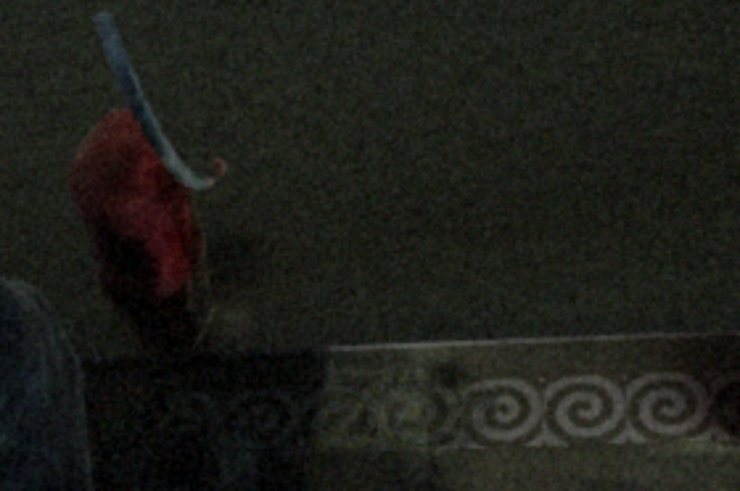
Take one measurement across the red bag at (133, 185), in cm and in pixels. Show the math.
Real size ≈ 13.9 cm
Opposite edges: (66, 179), (192, 191)
Apparent size = √((192 − 66)² + (191 − 179)²) = 127 px
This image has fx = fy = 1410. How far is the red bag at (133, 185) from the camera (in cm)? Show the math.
Distance = focal length × real size ÷ apparent size = 1410 × 13.9 ÷ 127 = 154.3 cm
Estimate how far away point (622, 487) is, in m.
1.571
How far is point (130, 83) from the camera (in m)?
1.350
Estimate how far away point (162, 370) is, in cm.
176.6
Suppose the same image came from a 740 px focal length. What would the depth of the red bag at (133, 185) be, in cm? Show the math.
Distance = focal length × real size ÷ apparent size = 740 × 13.9 ÷ 127 = 81.0 cm
